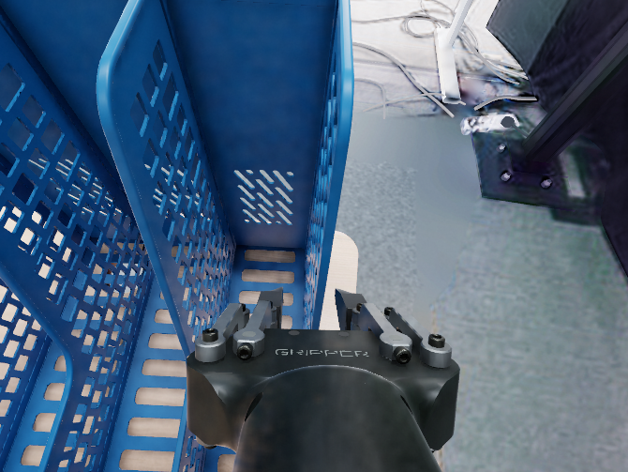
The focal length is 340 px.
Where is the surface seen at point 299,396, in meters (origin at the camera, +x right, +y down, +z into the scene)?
(-0.004, 0.037, 0.078)

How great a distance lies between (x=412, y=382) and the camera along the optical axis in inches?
4.18

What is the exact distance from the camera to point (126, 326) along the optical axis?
1.068ft

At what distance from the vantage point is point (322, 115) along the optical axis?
0.670ft

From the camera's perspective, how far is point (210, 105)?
20.5 centimetres

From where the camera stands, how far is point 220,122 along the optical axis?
0.711 ft

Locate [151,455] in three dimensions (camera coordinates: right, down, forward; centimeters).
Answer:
(-14.0, 18.7, 28.3)

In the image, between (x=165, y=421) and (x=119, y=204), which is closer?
(x=119, y=204)

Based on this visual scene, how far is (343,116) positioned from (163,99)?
14.1 centimetres

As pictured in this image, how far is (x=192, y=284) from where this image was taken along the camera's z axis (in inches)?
8.67

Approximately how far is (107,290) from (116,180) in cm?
8.9

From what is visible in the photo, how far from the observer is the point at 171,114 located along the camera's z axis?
0.17 m

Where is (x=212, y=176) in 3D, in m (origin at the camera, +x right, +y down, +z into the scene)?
(-0.080, -0.046, 0.256)

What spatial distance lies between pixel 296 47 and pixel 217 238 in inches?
6.72

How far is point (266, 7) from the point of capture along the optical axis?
155mm

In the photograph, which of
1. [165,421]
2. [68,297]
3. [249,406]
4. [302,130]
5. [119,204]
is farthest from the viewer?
[68,297]

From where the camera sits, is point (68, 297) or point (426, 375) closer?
point (426, 375)

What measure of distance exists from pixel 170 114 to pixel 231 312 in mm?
106

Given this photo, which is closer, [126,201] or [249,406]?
[249,406]

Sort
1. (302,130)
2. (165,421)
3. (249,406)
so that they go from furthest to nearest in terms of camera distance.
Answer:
(165,421) → (302,130) → (249,406)

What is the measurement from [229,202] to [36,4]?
17.7 centimetres

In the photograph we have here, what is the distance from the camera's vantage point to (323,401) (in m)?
0.07

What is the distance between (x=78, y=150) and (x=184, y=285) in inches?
4.68
